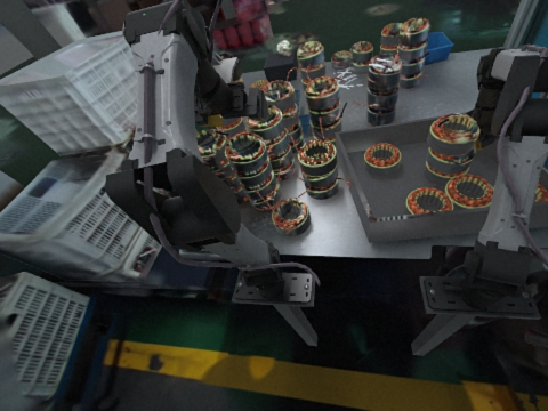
- Say how far the stator at (282, 101) is from pixel (434, 251).
- ~112.6 cm
- Tell me the distance from the camera to pixel (354, 180).
- ~67.3 cm
- Tell me how far into the scene pixel (434, 251) sits, measured from the camera.
- ~124.7 cm
